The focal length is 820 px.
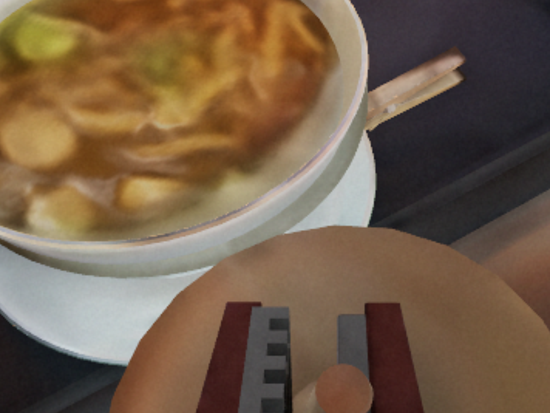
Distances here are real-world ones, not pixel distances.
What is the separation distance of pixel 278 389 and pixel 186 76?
29.1 centimetres

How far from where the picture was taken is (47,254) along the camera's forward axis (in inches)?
12.01

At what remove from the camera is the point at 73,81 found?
358 mm

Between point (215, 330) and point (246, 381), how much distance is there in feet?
0.103

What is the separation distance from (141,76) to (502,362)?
0.278 meters

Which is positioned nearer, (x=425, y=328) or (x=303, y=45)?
(x=425, y=328)

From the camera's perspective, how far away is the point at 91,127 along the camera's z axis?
341 millimetres

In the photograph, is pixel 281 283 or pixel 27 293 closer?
pixel 281 283

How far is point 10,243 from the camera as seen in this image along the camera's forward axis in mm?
314

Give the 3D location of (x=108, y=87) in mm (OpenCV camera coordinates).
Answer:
(-70, -50, 354)

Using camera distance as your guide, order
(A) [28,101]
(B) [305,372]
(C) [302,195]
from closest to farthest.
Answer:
1. (B) [305,372]
2. (C) [302,195]
3. (A) [28,101]

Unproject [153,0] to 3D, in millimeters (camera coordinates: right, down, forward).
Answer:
(-56, -95, 388)

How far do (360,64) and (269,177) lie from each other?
0.195 ft

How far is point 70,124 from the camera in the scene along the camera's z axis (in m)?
0.343

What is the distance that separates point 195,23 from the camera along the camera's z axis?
0.377 m

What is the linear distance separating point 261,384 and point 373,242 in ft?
0.133

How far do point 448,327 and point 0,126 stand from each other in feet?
0.918

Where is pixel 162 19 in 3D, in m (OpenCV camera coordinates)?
(-0.050, -0.084, 0.380)

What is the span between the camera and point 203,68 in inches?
14.13

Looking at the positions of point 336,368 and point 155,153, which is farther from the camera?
point 155,153

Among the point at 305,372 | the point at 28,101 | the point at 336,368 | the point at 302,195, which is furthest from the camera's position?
the point at 28,101

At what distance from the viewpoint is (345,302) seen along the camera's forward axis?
0.108 meters

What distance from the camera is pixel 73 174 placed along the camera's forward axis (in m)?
0.328
